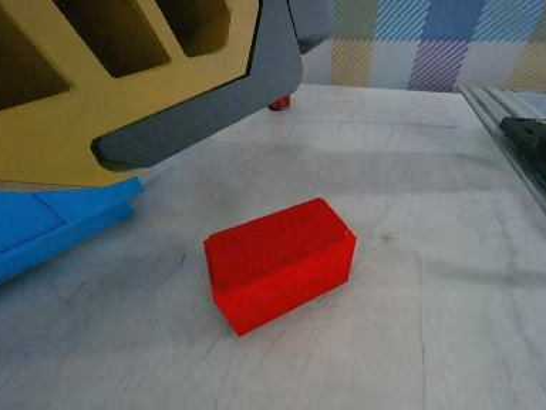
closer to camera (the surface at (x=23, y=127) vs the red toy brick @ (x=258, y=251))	The surface at (x=23, y=127)
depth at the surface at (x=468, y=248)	12.0 centimetres
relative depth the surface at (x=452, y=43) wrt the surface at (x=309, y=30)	30.6 centimetres
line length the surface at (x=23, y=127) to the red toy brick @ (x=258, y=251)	7.2 centimetres
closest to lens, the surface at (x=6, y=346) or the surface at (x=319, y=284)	The surface at (x=319, y=284)
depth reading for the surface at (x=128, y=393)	10.2 centimetres
